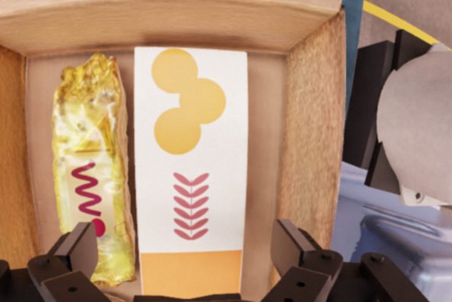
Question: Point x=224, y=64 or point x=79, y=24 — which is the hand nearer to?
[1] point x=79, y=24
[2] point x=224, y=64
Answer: 2

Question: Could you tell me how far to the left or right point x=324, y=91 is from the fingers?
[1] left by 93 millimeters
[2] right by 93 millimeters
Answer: 2

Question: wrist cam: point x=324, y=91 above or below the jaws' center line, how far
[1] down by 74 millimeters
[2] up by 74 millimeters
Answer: 2

